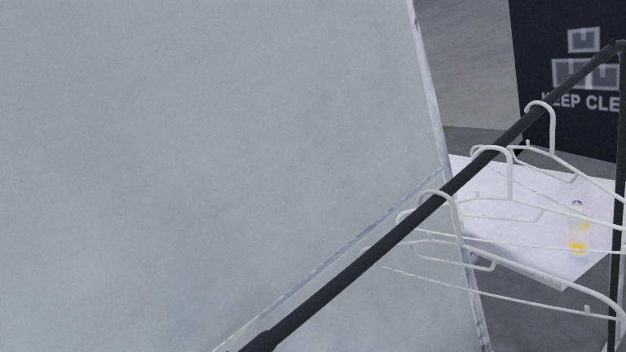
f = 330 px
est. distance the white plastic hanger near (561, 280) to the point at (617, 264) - 75.2 centimeters
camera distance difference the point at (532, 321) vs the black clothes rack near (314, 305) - 128.4 centimeters
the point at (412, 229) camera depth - 43.7 centimeters
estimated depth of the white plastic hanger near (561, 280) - 41.8 centimeters
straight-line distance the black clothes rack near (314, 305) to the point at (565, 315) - 185.4 centimeters
